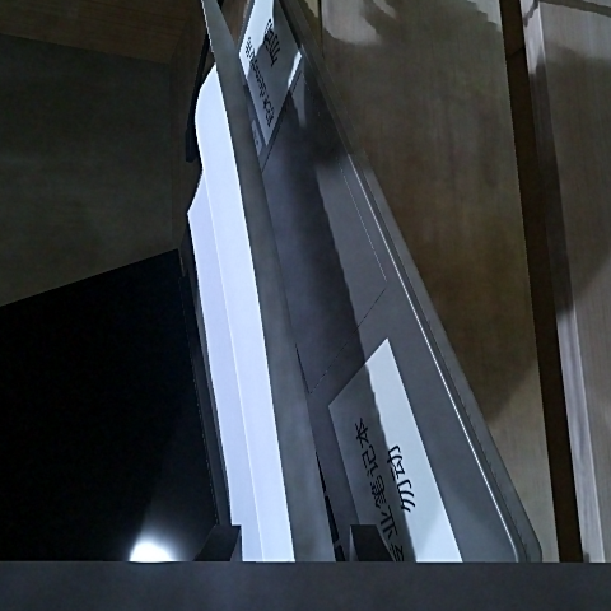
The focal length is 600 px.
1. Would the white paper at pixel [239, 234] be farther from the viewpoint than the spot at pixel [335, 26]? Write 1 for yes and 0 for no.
0
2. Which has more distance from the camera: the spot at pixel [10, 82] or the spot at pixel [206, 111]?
spot at pixel [10, 82]
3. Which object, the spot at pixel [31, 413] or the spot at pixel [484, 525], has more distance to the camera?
spot at pixel [31, 413]
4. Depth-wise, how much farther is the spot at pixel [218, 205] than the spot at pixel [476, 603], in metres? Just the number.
0.285
